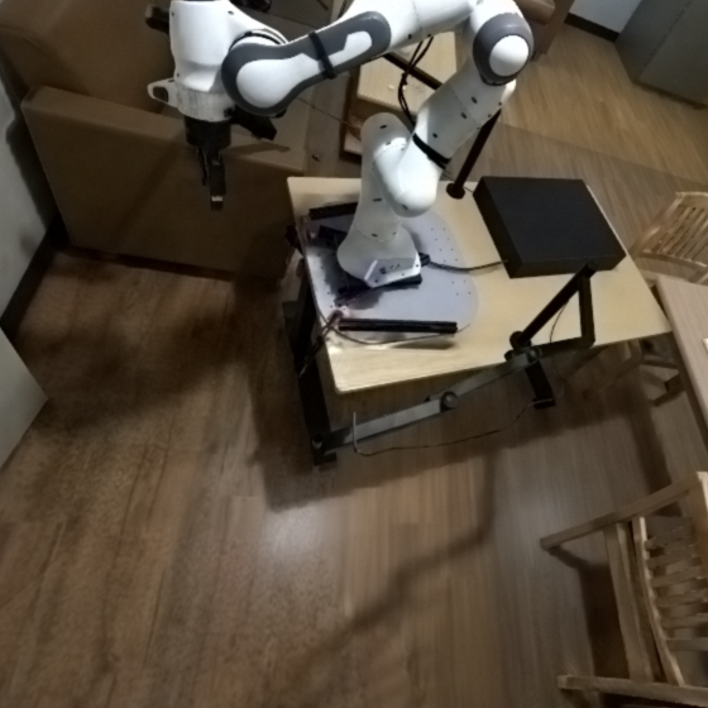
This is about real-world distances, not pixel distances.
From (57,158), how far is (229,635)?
57.15 inches

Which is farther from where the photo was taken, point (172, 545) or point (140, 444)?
point (140, 444)

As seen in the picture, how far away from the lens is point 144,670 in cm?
155.8

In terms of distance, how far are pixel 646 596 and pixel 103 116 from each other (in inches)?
78.10

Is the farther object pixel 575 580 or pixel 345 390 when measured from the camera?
pixel 575 580

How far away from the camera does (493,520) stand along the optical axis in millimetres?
1859

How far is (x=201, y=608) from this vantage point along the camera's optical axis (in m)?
1.63

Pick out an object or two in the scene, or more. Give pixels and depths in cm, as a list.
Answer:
- chair [704,647]: 105.9 cm

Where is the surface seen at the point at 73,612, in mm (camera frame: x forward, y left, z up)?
(1598, 678, -656)

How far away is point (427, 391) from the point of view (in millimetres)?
2060

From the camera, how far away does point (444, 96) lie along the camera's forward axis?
0.87 metres

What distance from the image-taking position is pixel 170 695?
5.051 feet

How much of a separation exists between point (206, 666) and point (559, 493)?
51.34 inches

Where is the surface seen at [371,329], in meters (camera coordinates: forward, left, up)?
(1.254, -0.071, 0.074)

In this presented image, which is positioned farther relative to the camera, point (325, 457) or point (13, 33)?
point (325, 457)

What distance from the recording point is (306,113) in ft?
6.66

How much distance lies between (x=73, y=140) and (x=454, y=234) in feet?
3.62

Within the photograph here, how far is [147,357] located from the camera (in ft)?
6.38
